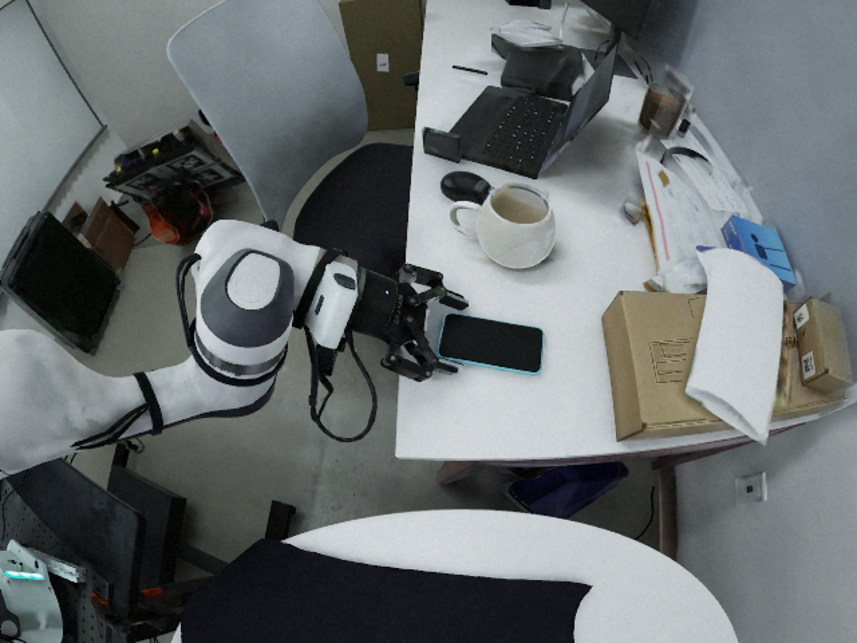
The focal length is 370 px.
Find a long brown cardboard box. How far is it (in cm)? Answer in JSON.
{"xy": [664, 328], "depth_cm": 41.0}
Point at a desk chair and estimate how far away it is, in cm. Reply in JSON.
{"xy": [299, 122], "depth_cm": 79.9}
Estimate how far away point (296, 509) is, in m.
1.082
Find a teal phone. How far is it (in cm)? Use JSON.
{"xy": [508, 346], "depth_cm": 49.3}
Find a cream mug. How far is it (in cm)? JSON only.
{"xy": [526, 212], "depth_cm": 56.5}
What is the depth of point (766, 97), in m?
0.445
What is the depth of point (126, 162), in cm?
131.7
